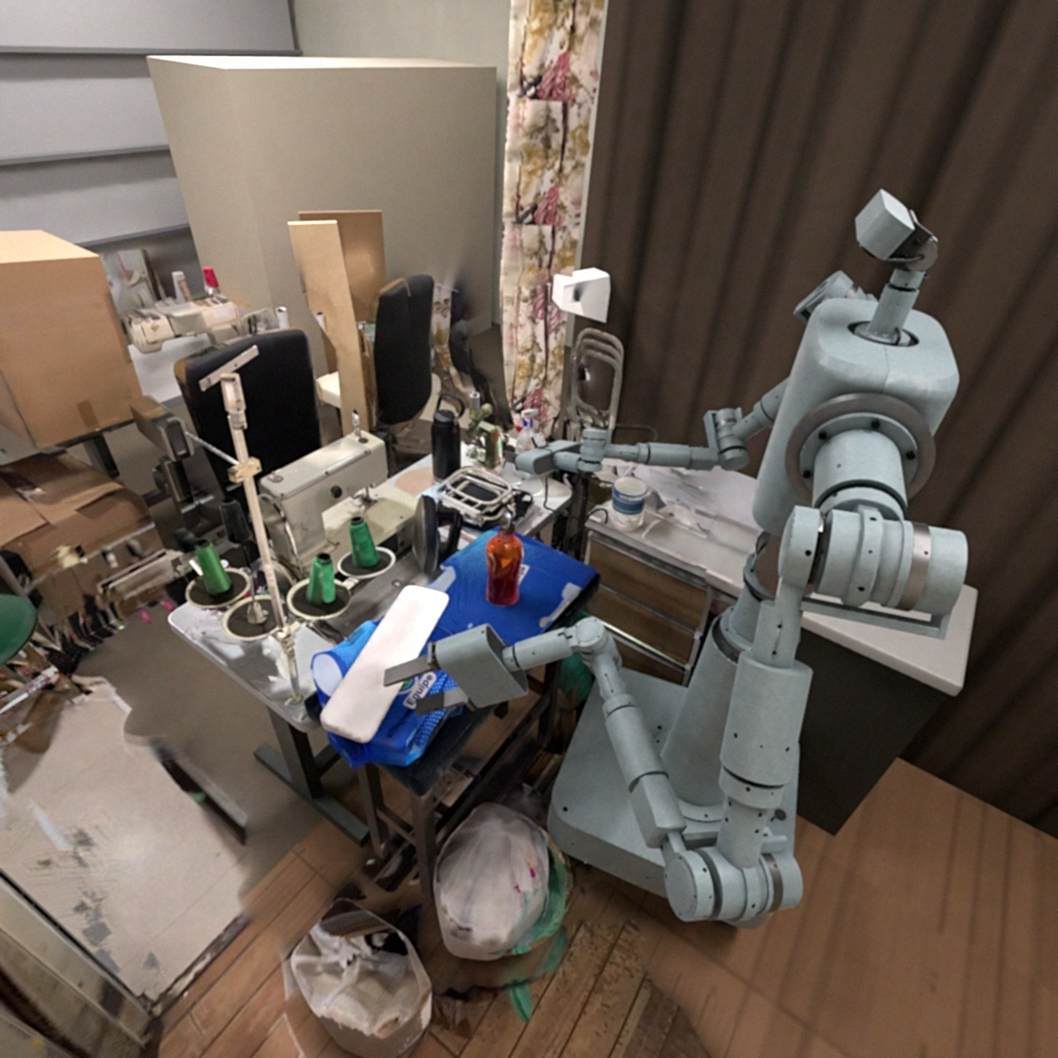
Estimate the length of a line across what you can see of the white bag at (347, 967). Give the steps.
True size ≈ 33.2 cm
Edge pixels: (309, 932), (419, 1033)
Size in the image = sqrt((419 - 309)^2 + (1033 - 932)^2) = 149 px
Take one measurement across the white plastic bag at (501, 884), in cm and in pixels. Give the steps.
True size ≈ 26.5 cm
Edge pixels: (434, 872), (545, 892)
Size in the image = sqrt((545 - 434)^2 + (892 - 872)^2) = 113 px
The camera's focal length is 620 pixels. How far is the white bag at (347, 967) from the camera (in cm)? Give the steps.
Depth = focal length * true size / size in the image = 620 * 33.2 / 149 = 138.1 cm
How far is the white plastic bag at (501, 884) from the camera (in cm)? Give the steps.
Depth = focal length * true size / size in the image = 620 * 26.5 / 113 = 145.4 cm
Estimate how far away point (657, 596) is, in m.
1.719
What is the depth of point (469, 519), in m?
1.706
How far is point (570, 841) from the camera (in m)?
1.485
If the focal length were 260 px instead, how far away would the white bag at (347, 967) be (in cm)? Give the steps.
Depth = focal length * true size / size in the image = 260 * 33.2 / 149 = 57.9 cm
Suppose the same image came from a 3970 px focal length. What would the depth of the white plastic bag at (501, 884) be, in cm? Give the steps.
Depth = focal length * true size / size in the image = 3970 * 26.5 / 113 = 931.0 cm
